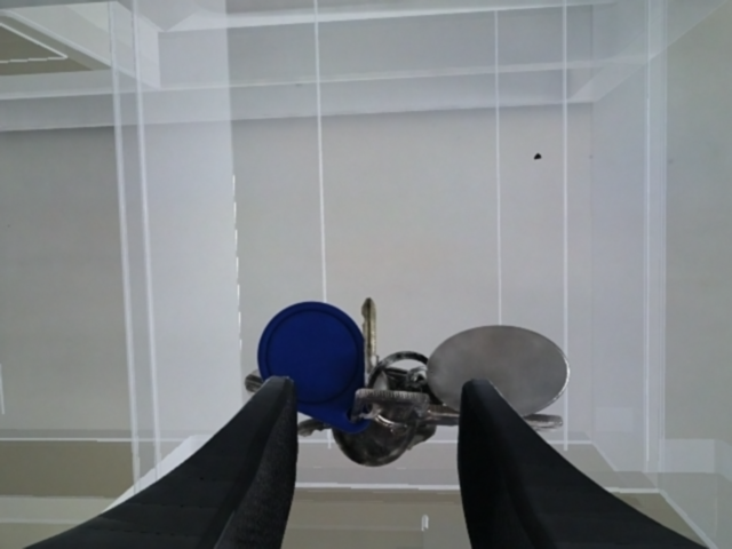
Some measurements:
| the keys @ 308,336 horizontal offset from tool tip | Left by 21 millimetres |
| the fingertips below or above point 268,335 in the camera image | Below |
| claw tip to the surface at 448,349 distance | 43 millimetres |
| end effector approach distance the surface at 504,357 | 40 millimetres |
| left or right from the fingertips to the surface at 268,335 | Left |
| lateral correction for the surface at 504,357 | Right |
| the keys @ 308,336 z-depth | 171 millimetres |
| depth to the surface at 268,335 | 171 millimetres |
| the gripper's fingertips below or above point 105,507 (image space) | Above |
